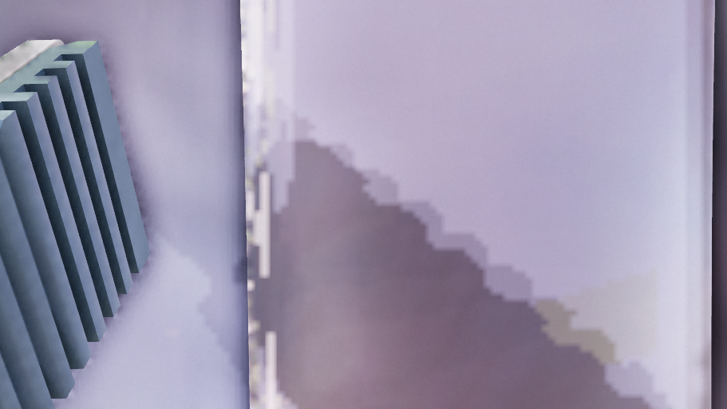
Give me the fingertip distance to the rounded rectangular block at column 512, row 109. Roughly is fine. Measured at the fingertips, my distance to the rounded rectangular block at column 512, row 109 is 1 cm.
